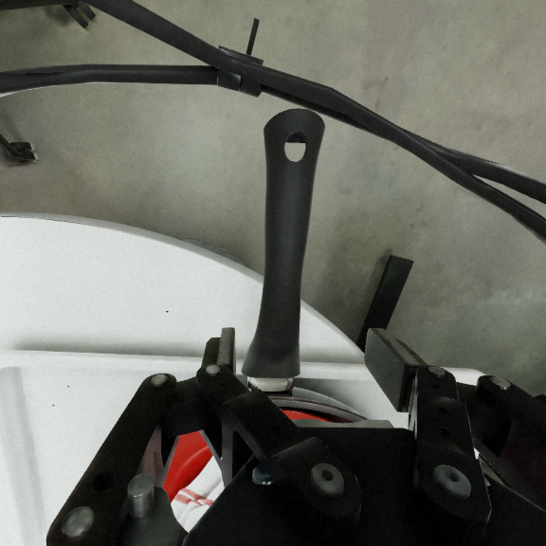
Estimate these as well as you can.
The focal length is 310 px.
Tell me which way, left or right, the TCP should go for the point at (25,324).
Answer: left
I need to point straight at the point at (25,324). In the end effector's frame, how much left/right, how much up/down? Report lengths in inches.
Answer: 8.8 to the left; 1.5 down
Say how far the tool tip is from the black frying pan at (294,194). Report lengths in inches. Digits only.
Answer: 3.0
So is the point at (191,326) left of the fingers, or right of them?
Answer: left
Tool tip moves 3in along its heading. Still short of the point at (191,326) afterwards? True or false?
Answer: true
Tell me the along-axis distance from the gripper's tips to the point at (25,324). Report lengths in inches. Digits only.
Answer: 4.0
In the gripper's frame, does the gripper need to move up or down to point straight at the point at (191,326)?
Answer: down
